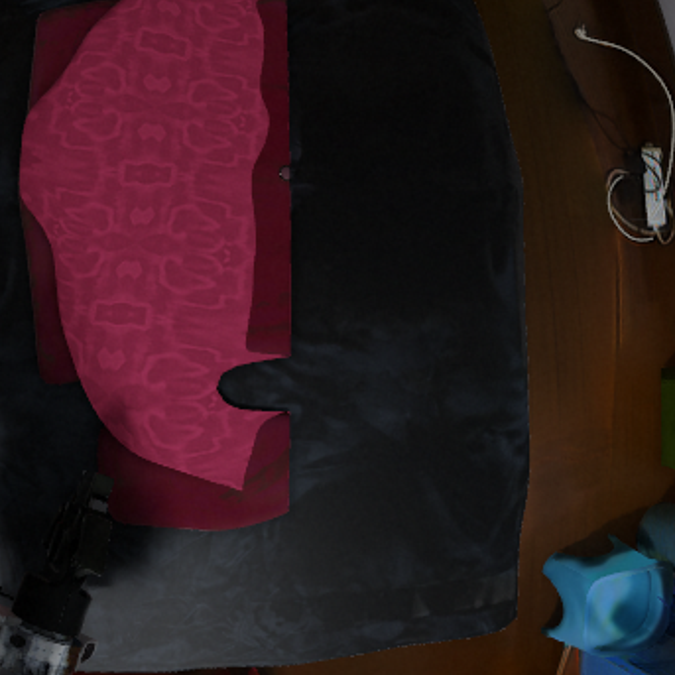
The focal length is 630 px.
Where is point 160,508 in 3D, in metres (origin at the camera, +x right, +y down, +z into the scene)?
(-0.206, 0.212, 0.724)

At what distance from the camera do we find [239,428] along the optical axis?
747 mm

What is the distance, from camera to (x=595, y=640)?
4.937 feet

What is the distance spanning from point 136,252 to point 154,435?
0.722 feet

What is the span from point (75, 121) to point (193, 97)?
0.506 ft

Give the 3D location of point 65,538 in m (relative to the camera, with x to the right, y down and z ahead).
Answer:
(-0.259, 0.209, 0.567)

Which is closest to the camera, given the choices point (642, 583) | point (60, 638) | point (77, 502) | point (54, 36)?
point (60, 638)

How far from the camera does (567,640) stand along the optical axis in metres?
1.567

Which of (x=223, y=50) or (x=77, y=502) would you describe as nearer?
(x=77, y=502)

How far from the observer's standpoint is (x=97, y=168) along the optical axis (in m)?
0.702

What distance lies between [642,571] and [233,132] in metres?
1.479

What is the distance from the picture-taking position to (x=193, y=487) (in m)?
0.733

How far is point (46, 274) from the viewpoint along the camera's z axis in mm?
693

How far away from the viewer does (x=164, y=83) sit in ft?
2.375

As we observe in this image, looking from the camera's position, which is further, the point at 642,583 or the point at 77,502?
the point at 642,583

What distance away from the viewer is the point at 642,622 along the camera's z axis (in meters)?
1.546

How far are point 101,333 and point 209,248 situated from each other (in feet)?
0.543
